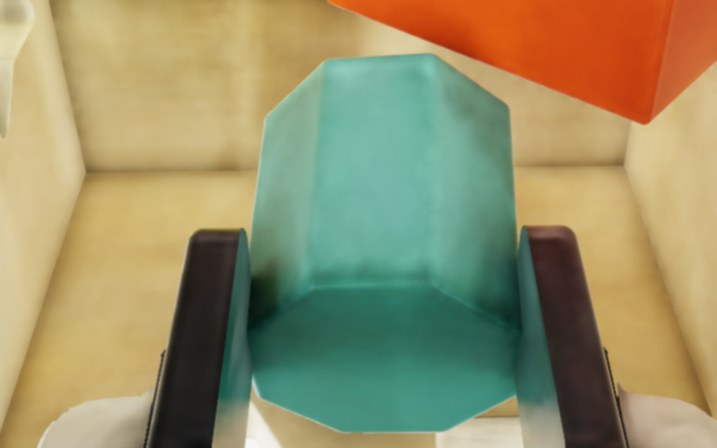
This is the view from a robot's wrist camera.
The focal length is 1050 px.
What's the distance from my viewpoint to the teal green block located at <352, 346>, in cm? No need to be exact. Around 14 cm.
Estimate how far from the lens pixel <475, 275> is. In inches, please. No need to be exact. It's 5 in away.
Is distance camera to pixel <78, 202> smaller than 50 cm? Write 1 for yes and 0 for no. 1
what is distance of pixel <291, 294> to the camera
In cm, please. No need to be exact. Approximately 13 cm.
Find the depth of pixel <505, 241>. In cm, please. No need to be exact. Approximately 14 cm.
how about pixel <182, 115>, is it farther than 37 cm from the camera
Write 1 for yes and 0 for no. 0
